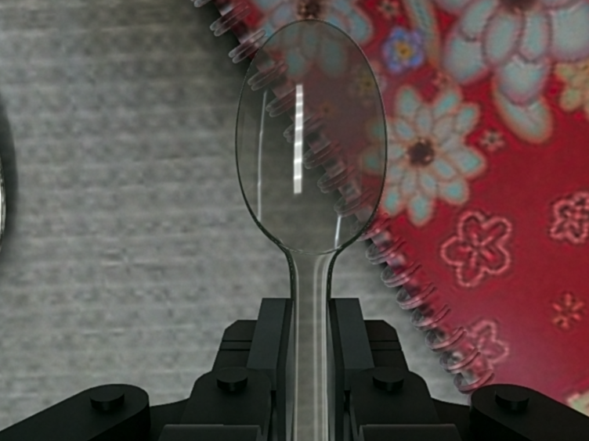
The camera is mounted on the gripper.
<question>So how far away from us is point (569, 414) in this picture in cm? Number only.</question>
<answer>10.5</answer>
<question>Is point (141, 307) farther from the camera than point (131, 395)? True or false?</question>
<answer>true</answer>
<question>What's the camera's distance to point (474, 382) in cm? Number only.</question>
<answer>23.8</answer>
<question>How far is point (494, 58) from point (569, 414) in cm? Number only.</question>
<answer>12.3</answer>
